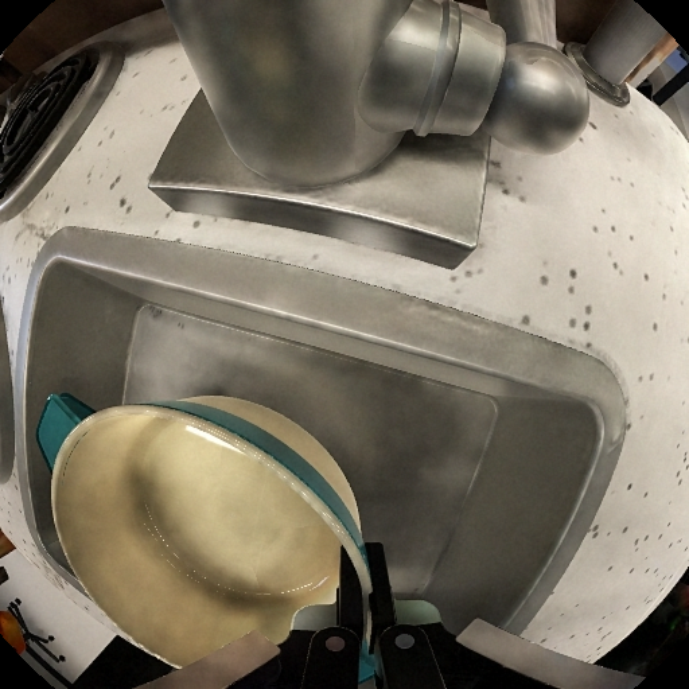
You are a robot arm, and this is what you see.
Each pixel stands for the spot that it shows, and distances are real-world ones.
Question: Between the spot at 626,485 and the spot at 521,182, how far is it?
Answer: about 11.9cm

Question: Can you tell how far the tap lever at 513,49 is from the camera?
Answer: about 3.0cm

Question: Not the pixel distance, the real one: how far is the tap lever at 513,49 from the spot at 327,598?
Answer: about 18.9cm

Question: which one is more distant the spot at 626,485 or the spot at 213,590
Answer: the spot at 213,590

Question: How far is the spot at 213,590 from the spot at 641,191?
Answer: about 28.2cm

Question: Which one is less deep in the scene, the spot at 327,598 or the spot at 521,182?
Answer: the spot at 521,182

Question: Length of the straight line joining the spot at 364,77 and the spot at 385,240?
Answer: about 4.3cm

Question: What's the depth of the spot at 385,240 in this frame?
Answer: about 7.4cm

